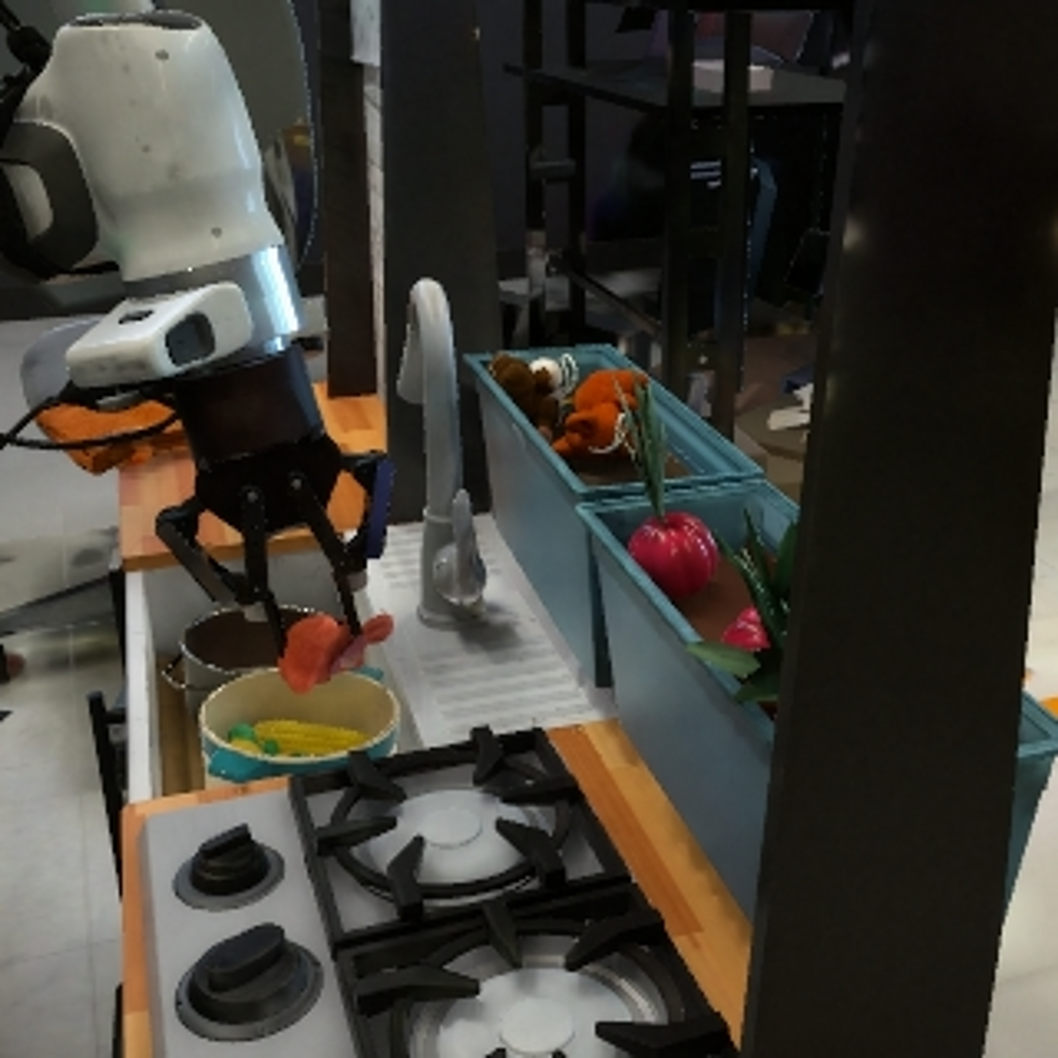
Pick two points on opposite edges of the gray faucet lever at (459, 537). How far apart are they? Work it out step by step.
True size ≈ 7.2 cm
Opposite edges: (459, 489), (459, 600)
Size in the image = 600 - 489 = 111 px
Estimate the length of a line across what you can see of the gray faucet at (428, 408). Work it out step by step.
True size ≈ 14.9 cm
Opposite edges: (419, 281), (437, 515)
Size in the image = √((437 - 419)² + (515 - 281)²) = 235 px
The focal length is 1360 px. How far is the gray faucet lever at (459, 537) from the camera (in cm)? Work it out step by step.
Depth = focal length · true size / size in the image = 1360 · 7.2 / 111 = 88.2 cm
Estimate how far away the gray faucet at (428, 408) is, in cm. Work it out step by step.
Depth = focal length · true size / size in the image = 1360 · 14.9 / 235 = 86.2 cm
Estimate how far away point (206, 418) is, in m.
0.727
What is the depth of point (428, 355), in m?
0.842
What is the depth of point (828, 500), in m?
0.368
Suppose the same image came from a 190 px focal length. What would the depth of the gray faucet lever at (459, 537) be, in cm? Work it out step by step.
Depth = focal length · true size / size in the image = 190 · 7.2 / 111 = 12.3 cm
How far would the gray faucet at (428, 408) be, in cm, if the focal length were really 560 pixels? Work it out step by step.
Depth = focal length · true size / size in the image = 560 · 14.9 / 235 = 35.5 cm
